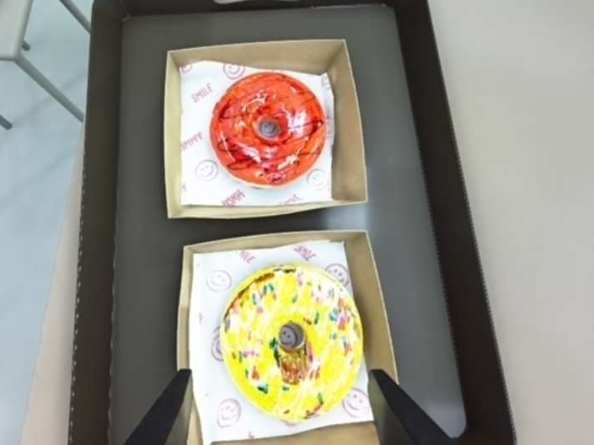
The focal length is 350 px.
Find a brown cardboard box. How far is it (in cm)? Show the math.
Location: (347, 108)
Edges: (164, 136), (360, 122)
Size in pixels = sqrt((360 - 164)^2 + (136 - 122)^2) = 196 px
True size ≈ 15.2 cm
Distance from the camera = focal length * true size / size in pixels = 350 * 15.2 / 196 = 27.1 cm
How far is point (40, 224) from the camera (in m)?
1.181
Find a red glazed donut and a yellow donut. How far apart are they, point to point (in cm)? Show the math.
Red glazed donut: pixel (253, 107), depth ≈ 27.0 cm
Yellow donut: pixel (328, 367), depth ≈ 22.6 cm
Gap across the image ≈ 18.3 cm
Depth gap = 27.0 - 22.6 = 4.4 cm
Straight-line distance = sqrt(gap across the image^2 + depth gap^2) = sqrt(18.3^2 + 4.4^2) = 18.8 cm
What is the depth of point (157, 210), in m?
0.283
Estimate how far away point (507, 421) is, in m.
0.229
